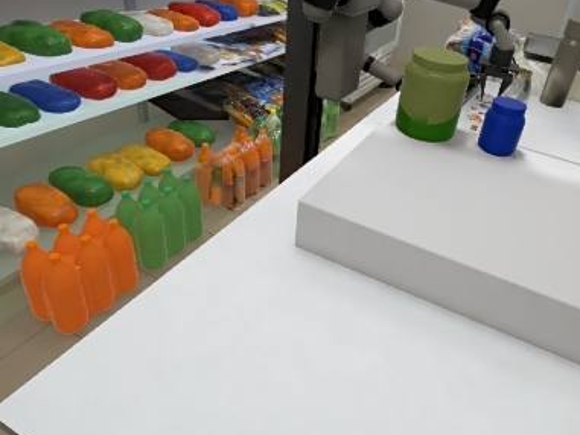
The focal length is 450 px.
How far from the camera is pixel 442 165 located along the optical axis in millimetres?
723

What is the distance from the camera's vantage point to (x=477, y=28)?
1473 mm

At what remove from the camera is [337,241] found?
62.8 cm

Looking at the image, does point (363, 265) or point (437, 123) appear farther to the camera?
point (437, 123)

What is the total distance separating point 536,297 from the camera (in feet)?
1.655

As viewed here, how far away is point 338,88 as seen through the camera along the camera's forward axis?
4.492 feet

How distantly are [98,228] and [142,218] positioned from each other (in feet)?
0.498

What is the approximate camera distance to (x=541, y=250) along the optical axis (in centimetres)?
55.8

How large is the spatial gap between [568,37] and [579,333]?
967 millimetres

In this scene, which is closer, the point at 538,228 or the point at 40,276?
the point at 538,228

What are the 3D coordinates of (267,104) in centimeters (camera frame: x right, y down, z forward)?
(-13.2, -70.8, 279.2)

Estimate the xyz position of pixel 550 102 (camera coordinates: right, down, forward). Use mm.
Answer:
(769, -335, 1194)

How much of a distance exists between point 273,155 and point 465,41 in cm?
140.3

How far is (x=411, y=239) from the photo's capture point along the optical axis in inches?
22.34

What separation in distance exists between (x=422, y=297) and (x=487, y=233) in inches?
4.88

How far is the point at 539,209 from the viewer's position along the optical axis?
63.2cm

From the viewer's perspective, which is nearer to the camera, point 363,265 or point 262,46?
point 363,265

